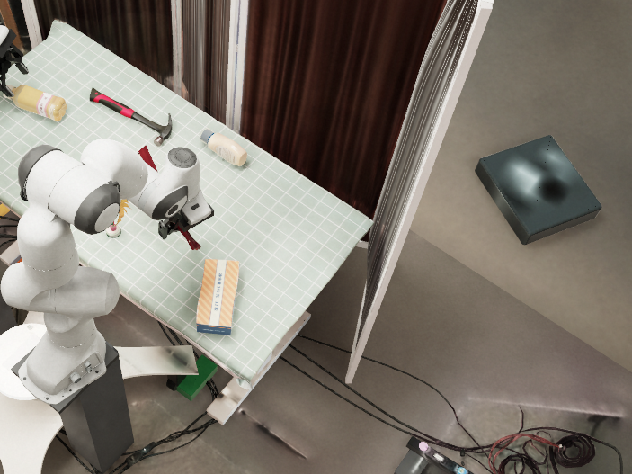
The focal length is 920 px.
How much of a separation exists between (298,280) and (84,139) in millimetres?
761

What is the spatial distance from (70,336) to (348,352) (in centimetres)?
128.1

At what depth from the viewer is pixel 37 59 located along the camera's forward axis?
2.810 meters

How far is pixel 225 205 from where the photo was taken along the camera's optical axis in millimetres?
2613

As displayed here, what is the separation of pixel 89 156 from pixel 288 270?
0.827m

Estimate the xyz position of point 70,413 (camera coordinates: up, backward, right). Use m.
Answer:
(-0.490, -2.561, -0.683)

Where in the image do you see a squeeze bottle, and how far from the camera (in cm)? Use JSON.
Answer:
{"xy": [224, 150], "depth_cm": 265.2}

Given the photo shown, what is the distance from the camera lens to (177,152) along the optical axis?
7.116ft

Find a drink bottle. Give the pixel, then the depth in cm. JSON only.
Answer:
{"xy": [42, 103], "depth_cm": 265.8}

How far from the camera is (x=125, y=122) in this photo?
2.722 meters

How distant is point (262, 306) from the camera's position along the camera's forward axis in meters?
2.462

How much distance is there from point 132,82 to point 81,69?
163mm

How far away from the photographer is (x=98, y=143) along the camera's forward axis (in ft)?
6.043

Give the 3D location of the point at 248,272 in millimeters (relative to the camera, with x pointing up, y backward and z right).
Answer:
(-98, -2508, -184)

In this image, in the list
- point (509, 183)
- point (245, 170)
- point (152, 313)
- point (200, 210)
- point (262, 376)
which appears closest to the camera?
point (200, 210)

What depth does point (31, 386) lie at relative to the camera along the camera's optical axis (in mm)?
2260

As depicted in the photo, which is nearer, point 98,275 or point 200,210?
point 98,275

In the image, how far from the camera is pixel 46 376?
2.215m

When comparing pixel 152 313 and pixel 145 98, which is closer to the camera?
pixel 152 313
